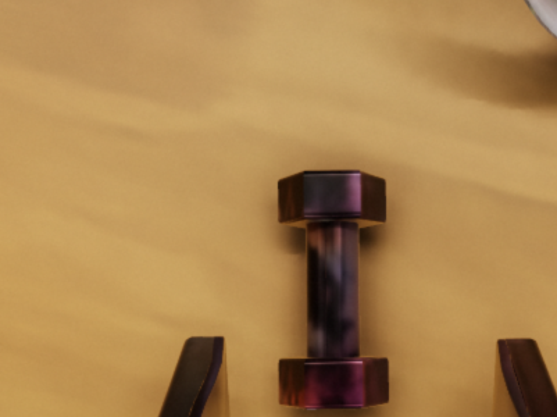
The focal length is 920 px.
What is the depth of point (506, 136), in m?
0.21
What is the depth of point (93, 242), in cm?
20.4
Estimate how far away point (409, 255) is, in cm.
20.5
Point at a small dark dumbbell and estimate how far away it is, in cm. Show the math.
Pixel: (332, 310)
Opposite edges: (333, 169), (333, 408)
Size in the image = 408 − 169 = 239 px
True size ≈ 4.7 cm
Depth = focal length × true size ÷ size in the image = 920 × 4.7 ÷ 239 = 18.1 cm
